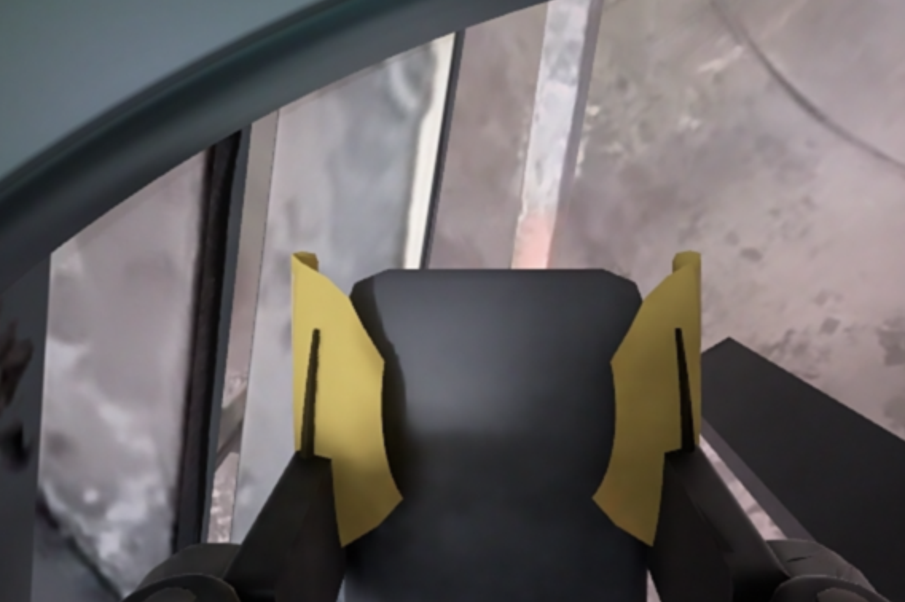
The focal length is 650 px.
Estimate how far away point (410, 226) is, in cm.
21.2
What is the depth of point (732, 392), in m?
0.947
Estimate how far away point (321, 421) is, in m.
0.093
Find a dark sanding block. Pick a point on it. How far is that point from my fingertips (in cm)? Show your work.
Where the fingertips would meet: pixel (495, 478), depth ~ 10.9 cm
Dark sanding block: pixel (475, 527), depth ~ 9.8 cm
Forward = object depth - fingertip depth = 9.8 - 10.9 = -1.1 cm
Right of the fingertips ~ -0.3 cm
Down from the fingertips ~ 0.5 cm
Straight-line distance = sqrt(forward**2 + right**2 + down**2) = sqrt((-1.1)**2 + (-0.3)**2 + 0.5**2) = 1.2 cm
